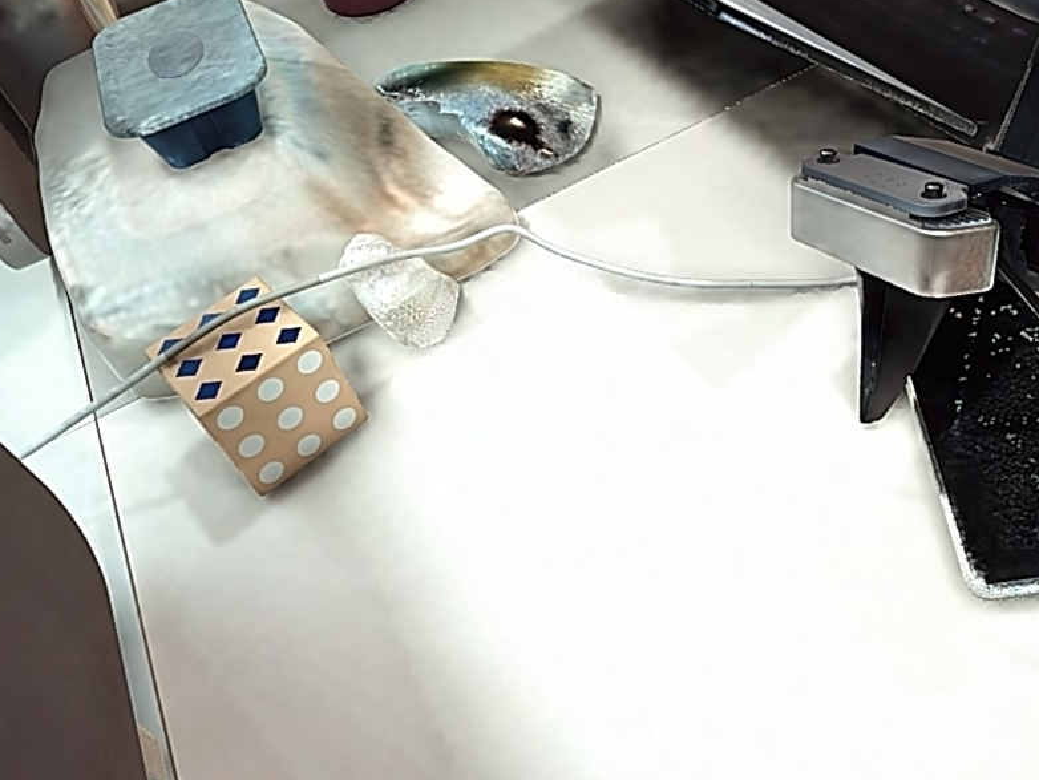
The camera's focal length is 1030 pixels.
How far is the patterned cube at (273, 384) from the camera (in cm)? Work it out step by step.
Actual span ≈ 5.8 cm
Endpoints: (208, 434), (326, 346)
Span in the image = √((326 - 208)² + (434 - 346)²) = 147 px
Distance = focal length · actual span / span in the image = 1030 · 5.8 / 147 = 40.6 cm
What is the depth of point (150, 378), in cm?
49.6
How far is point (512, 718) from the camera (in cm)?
36.6
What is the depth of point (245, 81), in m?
0.481
